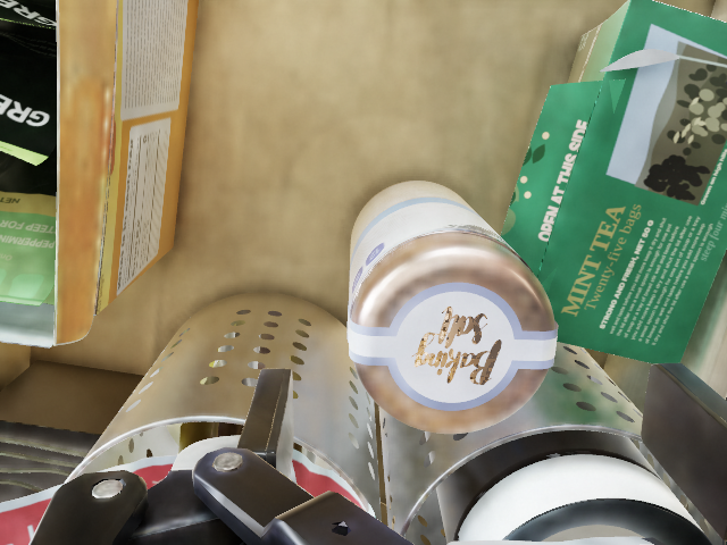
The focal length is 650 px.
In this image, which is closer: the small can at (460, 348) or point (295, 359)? small can at (460, 348)
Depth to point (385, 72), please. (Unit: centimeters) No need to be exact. 31
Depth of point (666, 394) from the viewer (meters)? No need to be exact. 0.15
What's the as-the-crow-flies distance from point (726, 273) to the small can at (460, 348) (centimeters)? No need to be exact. 13
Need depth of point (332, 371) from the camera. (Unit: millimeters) 277
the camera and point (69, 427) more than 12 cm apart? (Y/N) Y
